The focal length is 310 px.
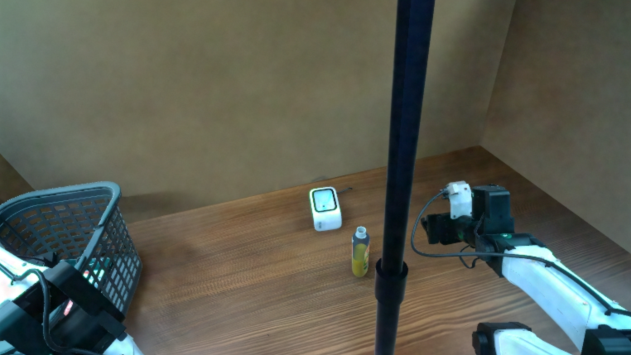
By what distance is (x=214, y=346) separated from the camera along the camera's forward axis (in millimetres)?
741

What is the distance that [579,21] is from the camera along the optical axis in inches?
33.42

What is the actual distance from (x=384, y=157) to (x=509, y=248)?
788mm

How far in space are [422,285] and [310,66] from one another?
0.704 meters

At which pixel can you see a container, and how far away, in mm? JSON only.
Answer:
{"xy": [362, 254], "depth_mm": 806}

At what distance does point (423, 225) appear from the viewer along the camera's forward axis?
2.529ft

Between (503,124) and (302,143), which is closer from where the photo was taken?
(302,143)

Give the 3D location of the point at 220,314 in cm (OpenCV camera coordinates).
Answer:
(-24.2, 35.2, 80.3)

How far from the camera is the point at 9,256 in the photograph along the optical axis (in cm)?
41.2

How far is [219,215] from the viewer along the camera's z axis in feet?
3.617

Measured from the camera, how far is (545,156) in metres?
1.056

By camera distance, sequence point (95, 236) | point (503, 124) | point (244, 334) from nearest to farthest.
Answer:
point (95, 236), point (244, 334), point (503, 124)

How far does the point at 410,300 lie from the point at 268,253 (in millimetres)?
420

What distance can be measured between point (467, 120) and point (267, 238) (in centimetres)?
91.0

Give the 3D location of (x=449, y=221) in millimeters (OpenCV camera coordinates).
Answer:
(292, 96, 688)

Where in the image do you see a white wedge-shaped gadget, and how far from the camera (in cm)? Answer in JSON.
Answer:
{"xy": [324, 217], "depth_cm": 98.6}

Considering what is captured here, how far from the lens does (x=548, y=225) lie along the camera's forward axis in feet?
3.187

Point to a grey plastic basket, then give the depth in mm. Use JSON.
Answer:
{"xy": [115, 291], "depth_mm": 750}

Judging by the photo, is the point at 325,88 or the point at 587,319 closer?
the point at 587,319

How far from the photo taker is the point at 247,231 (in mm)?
1033
